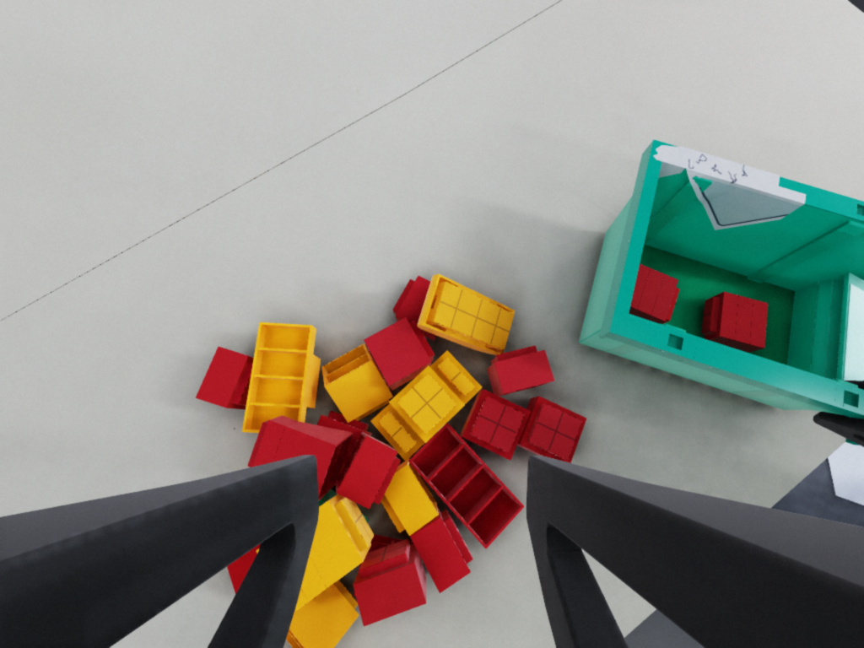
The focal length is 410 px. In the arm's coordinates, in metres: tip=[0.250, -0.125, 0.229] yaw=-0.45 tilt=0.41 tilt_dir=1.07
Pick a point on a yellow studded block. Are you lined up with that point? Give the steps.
Yellow studded block: pixel (402, 417)
Going straight down, the gripper lands at: (423, 443)
Offset right in the image ≈ -0.011 m
Offset up in the image ≈ 0.017 m
Image right, in the arm's axes = (cos(yaw), sin(yaw)) = (cos(-0.45), sin(-0.45)) = (0.900, -0.435)
Image up, in the arm's axes = (-sin(yaw), cos(yaw)) = (0.435, 0.900)
Move = offset right · image right + offset up · image up = -0.011 · (0.900, -0.435) + 0.017 · (0.435, 0.900) = (-0.003, 0.020) m
Target = tip + move = (0.250, -0.125) + (-0.003, 0.020) = (0.247, -0.105) m
Distance to move = √((-0.003)² + 0.020²) = 0.02022 m
Lined up (within 0.02 m)? 0.02022 ≥ 0.02, so no
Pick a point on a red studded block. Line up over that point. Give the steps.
Red studded block: pixel (486, 427)
Going straight down, the gripper lands at: (423, 443)
Offset right in the image ≈ 0.037 m
Offset up in the image ≈ 0.011 m
Image right, in the arm's axes = (cos(yaw), sin(yaw)) = (cos(-0.45), sin(-0.45)) = (0.900, -0.435)
Image up, in the arm's axes = (-sin(yaw), cos(yaw)) = (0.435, 0.900)
Move = offset right · image right + offset up · image up = 0.037 · (0.900, -0.435) + 0.011 · (0.435, 0.900) = (0.038, -0.006) m
Target = tip + move = (0.250, -0.125) + (0.038, -0.006) = (0.288, -0.131) m
Distance to move = √(0.038² + (-0.006)²) = 0.038 m
Already lined up (within 0.02 m)? 0.038 ≥ 0.02, so no
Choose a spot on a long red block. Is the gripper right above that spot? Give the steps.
Long red block: pixel (442, 464)
Going straight down, the gripper lands at: (423, 443)
Offset right in the image ≈ 0.011 m
Offset up in the image ≈ -0.010 m
Image right, in the arm's axes = (cos(yaw), sin(yaw)) = (cos(-0.45), sin(-0.45)) = (0.900, -0.435)
Image up, in the arm's axes = (-sin(yaw), cos(yaw)) = (0.435, 0.900)
Move = offset right · image right + offset up · image up = 0.011 · (0.900, -0.435) + (-0.010) · (0.435, 0.900) = (0.006, -0.014) m
Target = tip + move = (0.250, -0.125) + (0.006, -0.014) = (0.256, -0.139) m
Distance to move = √(0.006² + (-0.014)²) = 0.015 m
Lined up (within 0.02 m)? 0.015 < 0.02, so yes
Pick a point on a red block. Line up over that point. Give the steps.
Red block: pixel (381, 572)
Going straight down, the gripper lands at: (423, 443)
Offset right in the image ≈ -0.020 m
Offset up in the image ≈ -0.059 m
Image right, in the arm's axes = (cos(yaw), sin(yaw)) = (cos(-0.45), sin(-0.45)) = (0.900, -0.435)
Image up, in the arm's axes = (-sin(yaw), cos(yaw)) = (0.435, 0.900)
Move = offset right · image right + offset up · image up = -0.020 · (0.900, -0.435) + (-0.059) · (0.435, 0.900) = (-0.044, -0.044) m
Target = tip + move = (0.250, -0.125) + (-0.044, -0.044) = (0.206, -0.169) m
Distance to move = √((-0.044)² + (-0.044)²) = 0.062 m
Already lined up (within 0.02 m)? 0.062 ≥ 0.02, so no
